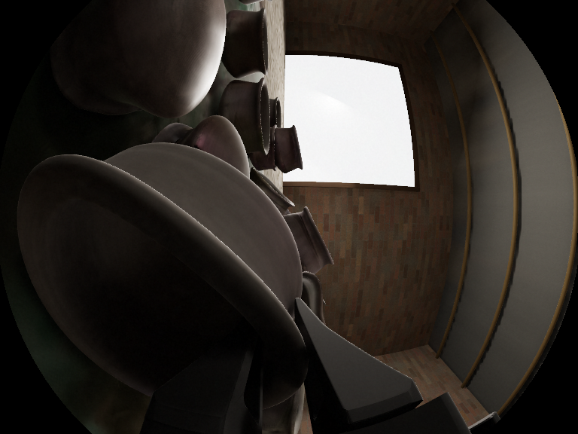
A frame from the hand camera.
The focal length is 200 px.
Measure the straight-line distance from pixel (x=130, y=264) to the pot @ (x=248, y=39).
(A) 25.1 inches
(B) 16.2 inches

B

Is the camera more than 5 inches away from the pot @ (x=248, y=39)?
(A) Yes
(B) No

A

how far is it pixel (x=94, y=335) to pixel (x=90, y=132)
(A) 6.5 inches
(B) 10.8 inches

A

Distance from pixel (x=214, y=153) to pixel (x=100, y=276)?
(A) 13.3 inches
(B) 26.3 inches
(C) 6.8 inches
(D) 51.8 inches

C

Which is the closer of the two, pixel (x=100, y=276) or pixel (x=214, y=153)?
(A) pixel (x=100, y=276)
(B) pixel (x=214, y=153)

A

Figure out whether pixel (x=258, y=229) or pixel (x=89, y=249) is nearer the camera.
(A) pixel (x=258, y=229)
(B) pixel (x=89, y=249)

A

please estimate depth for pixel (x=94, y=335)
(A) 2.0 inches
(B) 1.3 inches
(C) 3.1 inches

C

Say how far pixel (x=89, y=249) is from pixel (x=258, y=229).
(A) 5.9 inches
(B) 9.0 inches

A

